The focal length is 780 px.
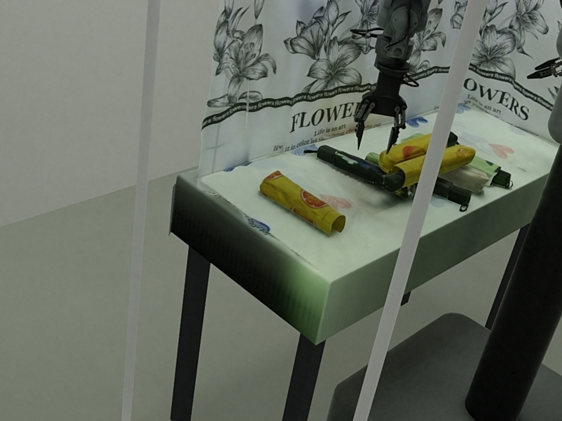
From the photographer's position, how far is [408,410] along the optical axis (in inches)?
73.41

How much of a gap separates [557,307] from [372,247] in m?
0.45

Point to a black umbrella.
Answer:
[395,182]

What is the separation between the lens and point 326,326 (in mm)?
1506

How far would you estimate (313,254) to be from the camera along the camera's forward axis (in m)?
1.51

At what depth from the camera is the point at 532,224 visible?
5.378 feet

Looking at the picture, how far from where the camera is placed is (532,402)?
76.99 inches

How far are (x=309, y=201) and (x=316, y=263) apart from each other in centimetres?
16.5

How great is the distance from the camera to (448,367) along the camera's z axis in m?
2.02

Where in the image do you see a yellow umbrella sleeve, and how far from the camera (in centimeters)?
[284, 196], 162.6 centimeters

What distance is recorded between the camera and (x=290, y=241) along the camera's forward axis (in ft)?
5.04

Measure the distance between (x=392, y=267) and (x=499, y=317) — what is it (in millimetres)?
339

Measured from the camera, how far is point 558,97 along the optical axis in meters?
1.47

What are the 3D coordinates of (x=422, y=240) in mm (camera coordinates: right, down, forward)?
(296, 62, 1636)

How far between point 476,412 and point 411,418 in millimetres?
160

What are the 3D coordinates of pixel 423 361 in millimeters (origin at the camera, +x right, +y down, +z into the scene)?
(370, 393, 2026)

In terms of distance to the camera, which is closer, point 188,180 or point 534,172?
point 188,180

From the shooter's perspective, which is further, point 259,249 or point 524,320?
point 524,320

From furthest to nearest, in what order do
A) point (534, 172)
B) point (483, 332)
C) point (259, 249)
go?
1. point (483, 332)
2. point (534, 172)
3. point (259, 249)
